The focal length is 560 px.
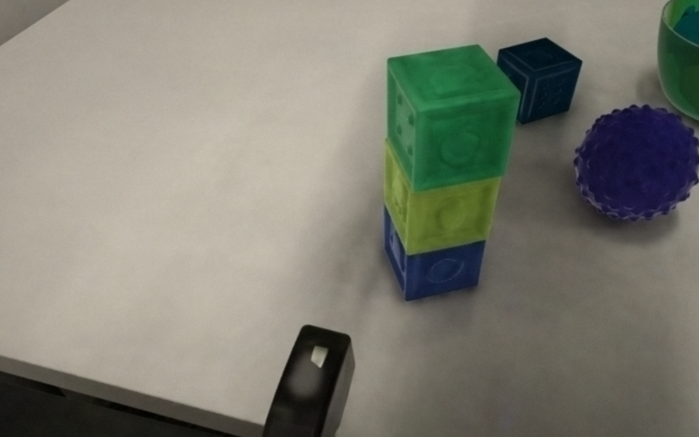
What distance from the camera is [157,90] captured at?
1.990 feet

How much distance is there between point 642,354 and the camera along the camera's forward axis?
35.1 centimetres

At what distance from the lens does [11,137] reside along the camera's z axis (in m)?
0.553

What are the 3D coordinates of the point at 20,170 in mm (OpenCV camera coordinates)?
(-302, -44, 514)

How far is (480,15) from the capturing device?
2.313 feet

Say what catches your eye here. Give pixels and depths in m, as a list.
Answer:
- light green block (422, 212): 0.325 m
- purple ball (662, 150): 0.376 m
- green cube (471, 118): 0.285 m

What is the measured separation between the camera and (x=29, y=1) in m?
0.735

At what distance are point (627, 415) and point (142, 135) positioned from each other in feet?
1.534

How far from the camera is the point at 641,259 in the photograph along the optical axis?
40.7cm

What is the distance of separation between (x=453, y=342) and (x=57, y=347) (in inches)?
10.33

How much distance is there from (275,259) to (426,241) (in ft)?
0.427

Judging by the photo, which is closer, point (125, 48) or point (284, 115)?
point (284, 115)

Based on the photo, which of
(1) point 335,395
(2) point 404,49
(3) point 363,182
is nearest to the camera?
(1) point 335,395

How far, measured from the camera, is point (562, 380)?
340mm

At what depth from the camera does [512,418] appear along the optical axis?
32.4 cm

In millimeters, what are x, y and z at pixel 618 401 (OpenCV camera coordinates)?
(158, 108, 329)

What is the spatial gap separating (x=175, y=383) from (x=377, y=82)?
0.379 m

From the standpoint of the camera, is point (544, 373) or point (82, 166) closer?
point (544, 373)
